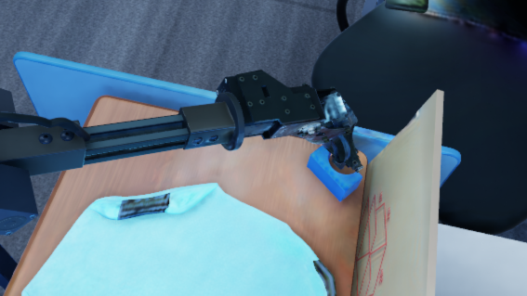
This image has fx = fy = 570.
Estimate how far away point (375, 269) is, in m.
0.574
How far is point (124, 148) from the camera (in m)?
0.421
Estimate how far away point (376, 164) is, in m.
0.673
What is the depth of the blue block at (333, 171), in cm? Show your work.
Physical size ≈ 6.3 cm
Edges: (314, 152), (353, 191)
Size in pixels = √((353 - 314)² + (191 - 152)²) = 55 px
Distance from the camera = focal length · physical size / size in pixels = 570 · 6.3 / 55 = 65.3 cm
